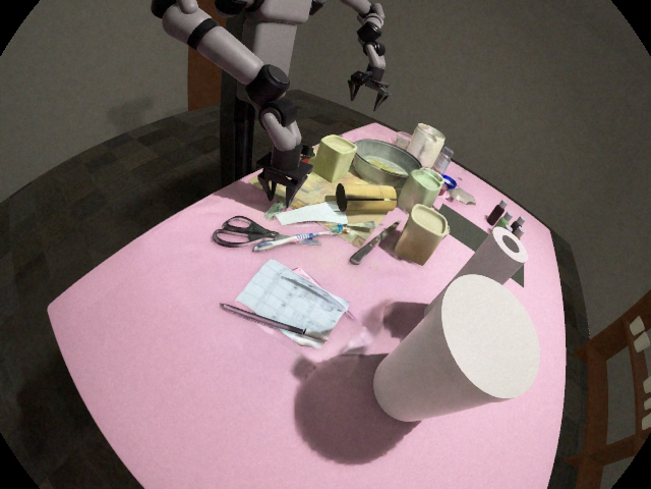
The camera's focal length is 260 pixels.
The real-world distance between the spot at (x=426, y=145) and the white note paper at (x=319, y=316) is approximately 75cm.
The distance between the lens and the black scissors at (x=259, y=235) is 49cm.
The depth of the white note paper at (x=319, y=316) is 41cm.
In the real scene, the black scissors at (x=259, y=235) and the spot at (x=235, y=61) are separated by 33cm, point to point.
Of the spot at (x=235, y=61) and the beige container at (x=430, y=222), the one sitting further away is the beige container at (x=430, y=222).
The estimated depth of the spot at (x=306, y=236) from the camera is 51cm.
